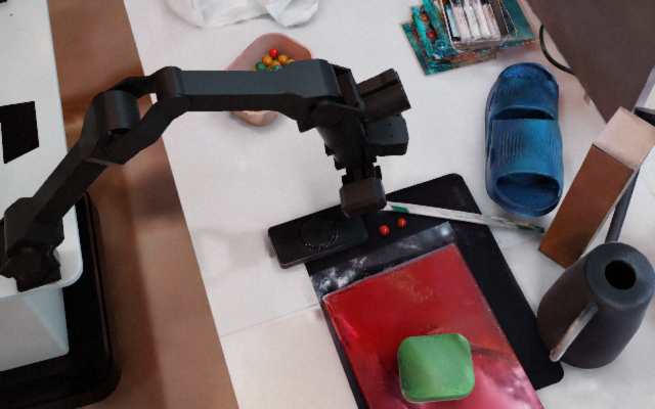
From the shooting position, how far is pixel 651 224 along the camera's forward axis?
3.965 ft

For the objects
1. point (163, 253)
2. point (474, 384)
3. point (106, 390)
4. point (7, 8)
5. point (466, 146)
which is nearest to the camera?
point (474, 384)

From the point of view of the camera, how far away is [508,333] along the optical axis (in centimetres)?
111.9

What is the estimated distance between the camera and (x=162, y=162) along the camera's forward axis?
219.9 cm

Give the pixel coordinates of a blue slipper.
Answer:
(515, 171)

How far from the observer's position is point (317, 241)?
1.183 meters

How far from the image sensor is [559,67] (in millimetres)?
1365

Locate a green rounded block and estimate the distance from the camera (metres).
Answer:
(437,359), 1.044 metres

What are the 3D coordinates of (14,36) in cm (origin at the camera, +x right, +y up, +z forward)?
(-57.7, 31.1, 144.8)

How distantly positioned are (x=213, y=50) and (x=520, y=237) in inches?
25.02

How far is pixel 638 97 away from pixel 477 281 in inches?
14.35

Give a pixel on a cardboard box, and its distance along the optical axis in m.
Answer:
[599,201], 1.001 m

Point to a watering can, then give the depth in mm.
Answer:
(588, 308), 968 mm

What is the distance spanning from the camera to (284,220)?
1.229 meters

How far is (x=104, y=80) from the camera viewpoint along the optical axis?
2.357 meters

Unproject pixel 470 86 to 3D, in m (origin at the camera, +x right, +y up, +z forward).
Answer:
(0.247, 0.204, 1.356)

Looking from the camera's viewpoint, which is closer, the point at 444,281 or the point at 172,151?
the point at 444,281

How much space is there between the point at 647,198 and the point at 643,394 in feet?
1.048

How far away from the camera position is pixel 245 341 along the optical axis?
112.9cm

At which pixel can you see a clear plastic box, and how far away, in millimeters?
[505,37], 1293 millimeters

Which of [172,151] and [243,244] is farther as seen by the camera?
[172,151]

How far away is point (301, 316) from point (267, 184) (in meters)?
0.236
